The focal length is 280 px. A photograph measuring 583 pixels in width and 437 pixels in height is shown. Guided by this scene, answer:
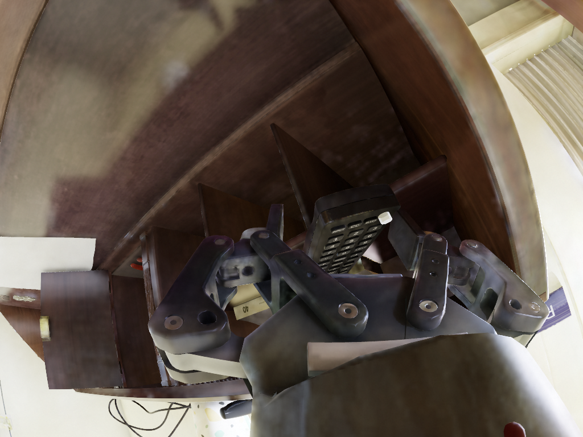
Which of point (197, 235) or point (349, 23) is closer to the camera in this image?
point (349, 23)

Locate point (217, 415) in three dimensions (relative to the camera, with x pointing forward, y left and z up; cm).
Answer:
(24.5, 8.2, -21.8)

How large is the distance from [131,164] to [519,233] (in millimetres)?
335

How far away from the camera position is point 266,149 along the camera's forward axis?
12.34 inches

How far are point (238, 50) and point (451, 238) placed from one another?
0.382 meters

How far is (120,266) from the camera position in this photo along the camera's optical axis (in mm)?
449

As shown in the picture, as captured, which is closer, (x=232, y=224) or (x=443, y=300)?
(x=443, y=300)

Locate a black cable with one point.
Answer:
(131, 429)

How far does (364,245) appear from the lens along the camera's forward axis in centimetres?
19.5

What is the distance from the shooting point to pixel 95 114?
194 mm

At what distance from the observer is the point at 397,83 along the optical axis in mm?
187

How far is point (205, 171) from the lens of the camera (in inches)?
12.33

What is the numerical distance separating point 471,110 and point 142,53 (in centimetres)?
21.9

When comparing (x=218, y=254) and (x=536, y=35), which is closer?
(x=218, y=254)

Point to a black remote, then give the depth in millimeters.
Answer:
(345, 211), 145 millimeters

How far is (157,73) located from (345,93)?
0.185 meters

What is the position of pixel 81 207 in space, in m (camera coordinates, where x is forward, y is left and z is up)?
(0.291, 0.275, 0.014)

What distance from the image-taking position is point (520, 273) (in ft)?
0.361

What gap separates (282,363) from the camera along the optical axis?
2.47 inches
